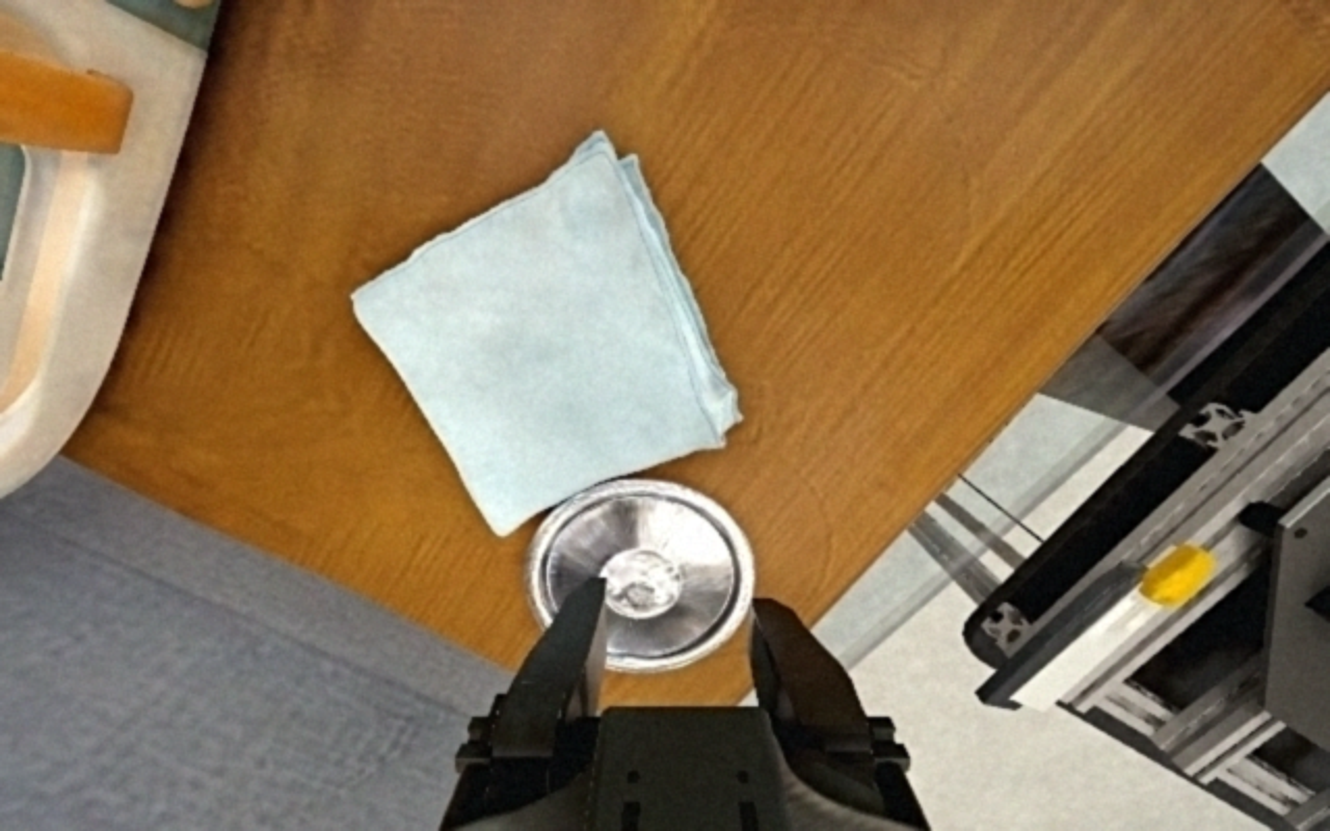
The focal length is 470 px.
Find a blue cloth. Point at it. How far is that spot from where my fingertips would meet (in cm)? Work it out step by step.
Where the fingertips would meet: pixel (678, 622), depth ≈ 15.0 cm
Blue cloth: pixel (630, 379), depth ≈ 16.7 cm
Forward = object depth - fingertip depth = 16.7 - 15.0 = 1.7 cm
Right of the fingertips ≈ -1.6 cm
Down from the fingertips ≈ -7.9 cm
Total distance = sqrt(forward^2 + right^2 + down^2) = sqrt(1.7^2 + (-1.6)^2 + (-7.9)^2) = 8.2 cm
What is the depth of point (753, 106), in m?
0.152
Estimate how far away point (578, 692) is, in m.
0.113
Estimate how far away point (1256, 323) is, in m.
0.398
